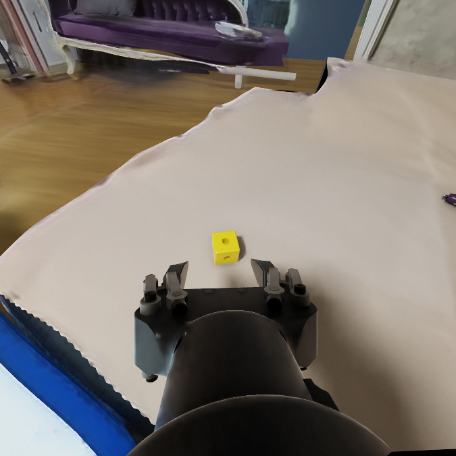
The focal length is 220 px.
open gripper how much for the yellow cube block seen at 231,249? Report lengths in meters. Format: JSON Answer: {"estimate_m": 0.04}
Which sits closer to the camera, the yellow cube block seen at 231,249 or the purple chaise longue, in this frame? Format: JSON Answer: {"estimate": "yellow cube block"}
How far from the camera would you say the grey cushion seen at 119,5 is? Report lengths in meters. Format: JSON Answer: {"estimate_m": 1.50}
